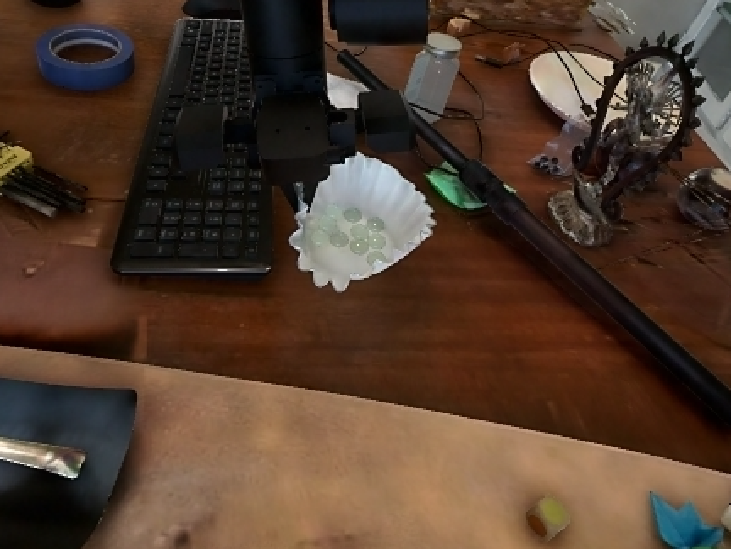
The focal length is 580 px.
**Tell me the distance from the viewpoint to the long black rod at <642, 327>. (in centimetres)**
The distance between the lens and the long black rod at <642, 327> is 55.5 cm.

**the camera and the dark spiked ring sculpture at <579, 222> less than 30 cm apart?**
no

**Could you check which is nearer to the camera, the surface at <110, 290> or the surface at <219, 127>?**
Of the surface at <110, 290> and the surface at <219, 127>, nearest the camera position is the surface at <219, 127>.

